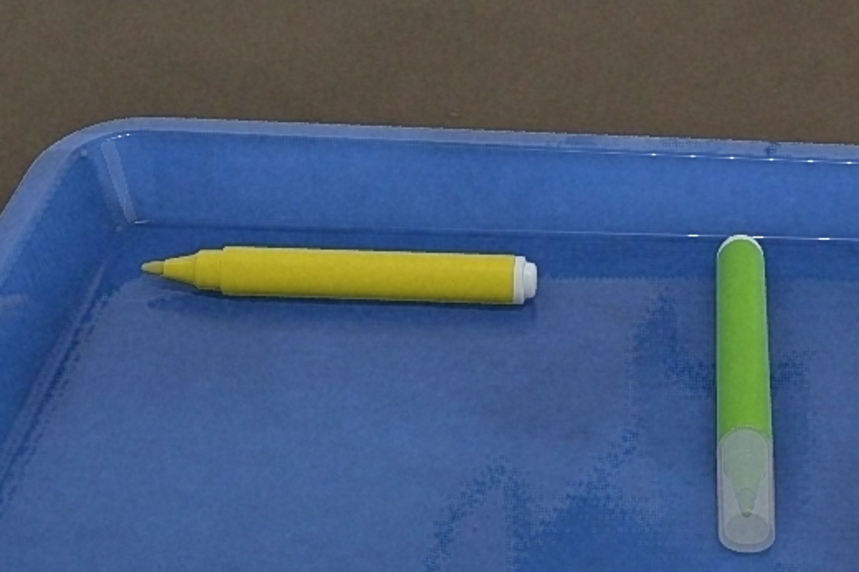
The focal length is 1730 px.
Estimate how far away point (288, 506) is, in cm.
47.5
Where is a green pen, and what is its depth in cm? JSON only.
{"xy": [732, 300], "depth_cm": 53.1}
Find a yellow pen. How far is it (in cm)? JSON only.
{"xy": [215, 265], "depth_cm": 55.2}
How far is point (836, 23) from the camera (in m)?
0.721
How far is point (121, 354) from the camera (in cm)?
53.3
